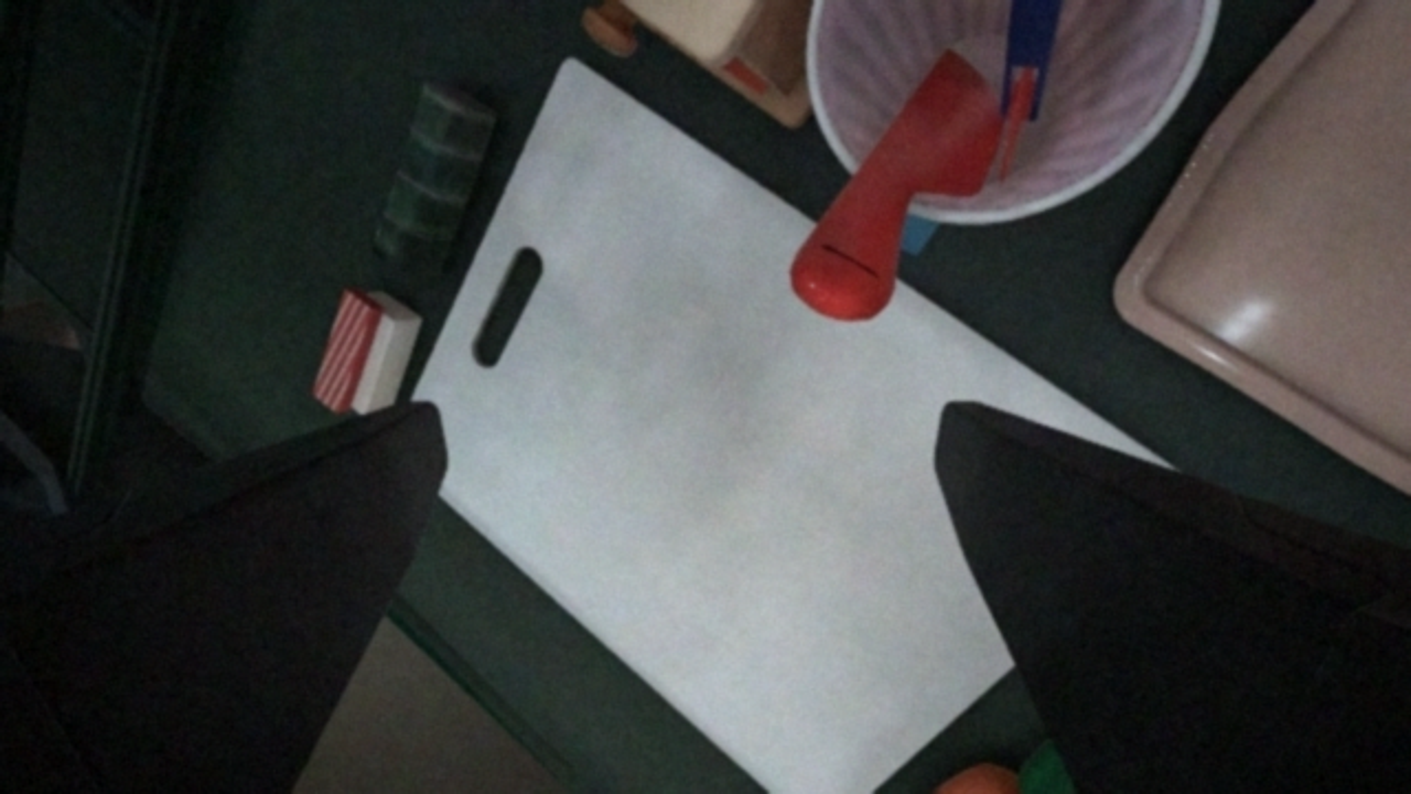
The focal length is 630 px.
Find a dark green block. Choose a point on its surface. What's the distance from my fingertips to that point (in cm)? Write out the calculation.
Where the fingertips would meet: pixel (690, 438), depth ~ 8.9 cm
Dark green block: pixel (439, 137), depth ~ 33.3 cm
Ahead = object depth - fingertip depth = 33.3 - 8.9 = 24.4 cm
Right of the fingertips ~ -13.9 cm
Down from the fingertips ~ -14.3 cm
Straight-line distance = sqrt(ahead**2 + right**2 + down**2) = sqrt(24.4**2 + (-13.9)**2 + (-14.3)**2) = 31.5 cm
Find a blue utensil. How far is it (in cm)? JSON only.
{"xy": [1039, 23], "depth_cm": 18.2}
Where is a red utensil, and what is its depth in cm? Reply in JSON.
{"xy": [863, 228], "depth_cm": 15.4}
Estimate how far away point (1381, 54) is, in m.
0.22
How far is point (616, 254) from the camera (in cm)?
33.9
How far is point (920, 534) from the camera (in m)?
0.31
